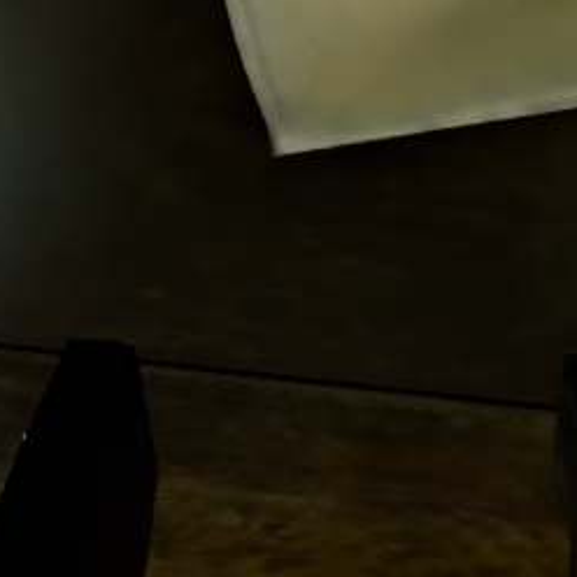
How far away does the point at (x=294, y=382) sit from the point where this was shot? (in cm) 28.3
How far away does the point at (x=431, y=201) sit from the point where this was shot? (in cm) 25.8
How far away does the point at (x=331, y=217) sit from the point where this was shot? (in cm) 26.2
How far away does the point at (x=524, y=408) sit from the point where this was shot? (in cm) 28.2
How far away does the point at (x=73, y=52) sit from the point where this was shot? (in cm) 24.9
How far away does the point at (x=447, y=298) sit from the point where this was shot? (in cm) 26.9
